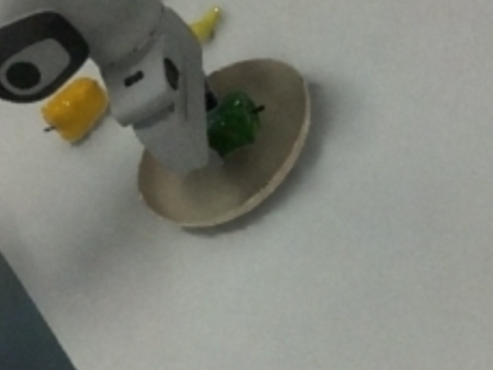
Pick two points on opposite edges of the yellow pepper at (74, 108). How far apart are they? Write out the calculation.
True span ≈ 8.8 cm
Opposite edges: (53, 130), (98, 85)
Span in the image = sqrt((98 - 53)^2 + (130 - 85)^2) = 64 px
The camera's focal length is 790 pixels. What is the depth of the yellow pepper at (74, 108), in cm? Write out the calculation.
Distance = focal length * true span / span in the image = 790 * 8.8 / 64 = 108.6 cm
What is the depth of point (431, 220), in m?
0.686
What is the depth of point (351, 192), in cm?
75.8
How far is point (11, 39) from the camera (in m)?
0.701
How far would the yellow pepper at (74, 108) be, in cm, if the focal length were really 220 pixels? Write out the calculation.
Distance = focal length * true span / span in the image = 220 * 8.8 / 64 = 30.3 cm
